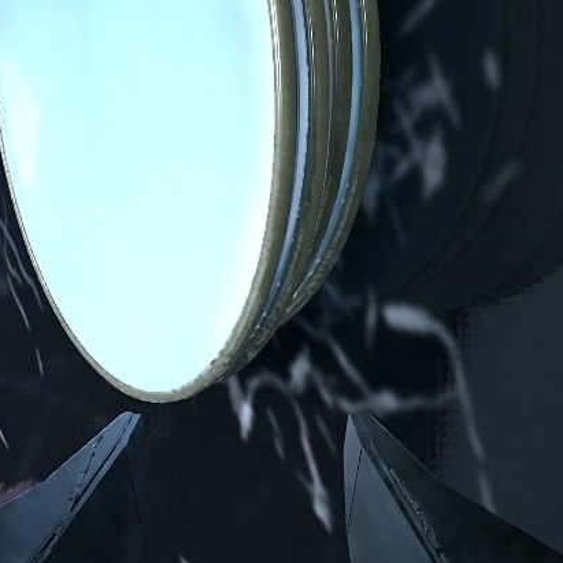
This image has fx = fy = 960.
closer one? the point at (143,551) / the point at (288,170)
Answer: the point at (288,170)
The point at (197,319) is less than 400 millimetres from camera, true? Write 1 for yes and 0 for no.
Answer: 1
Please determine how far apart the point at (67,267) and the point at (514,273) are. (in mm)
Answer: 123 millimetres
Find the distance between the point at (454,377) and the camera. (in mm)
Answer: 212 millimetres
